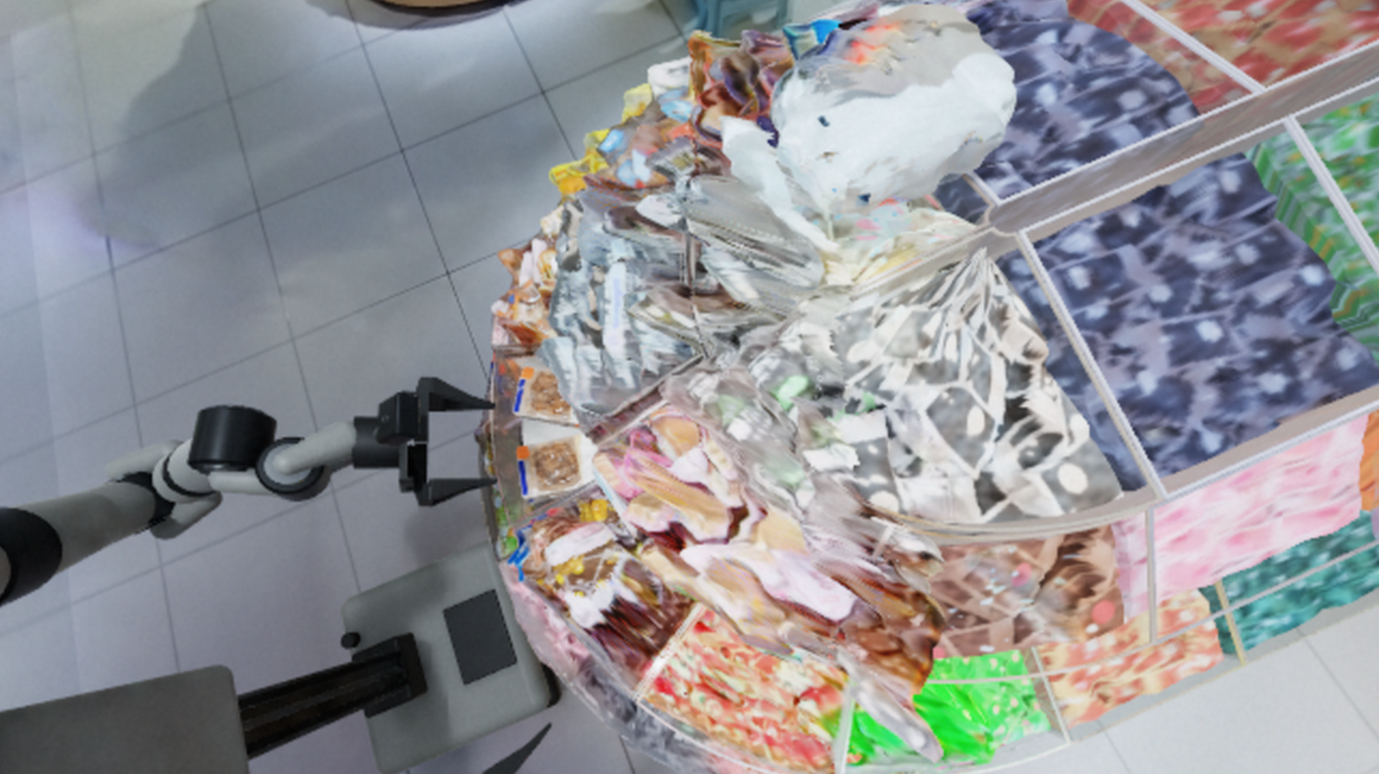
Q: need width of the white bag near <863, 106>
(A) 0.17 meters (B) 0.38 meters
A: A
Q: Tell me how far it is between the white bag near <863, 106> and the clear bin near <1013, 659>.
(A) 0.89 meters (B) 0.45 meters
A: B
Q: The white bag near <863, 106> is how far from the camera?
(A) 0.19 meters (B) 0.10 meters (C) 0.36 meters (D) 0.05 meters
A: C
